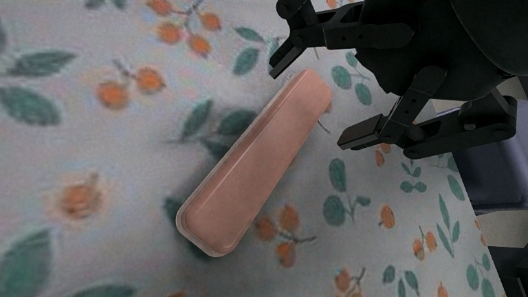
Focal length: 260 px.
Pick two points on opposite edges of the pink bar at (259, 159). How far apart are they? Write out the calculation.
Physical size ~ 4.4 cm
Edges: (240, 143), (281, 177)
Size in pixels = sqrt((281 - 240)**2 + (177 - 143)**2) = 53 px
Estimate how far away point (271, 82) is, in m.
0.262
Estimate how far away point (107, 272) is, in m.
0.160
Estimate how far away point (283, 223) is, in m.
0.227
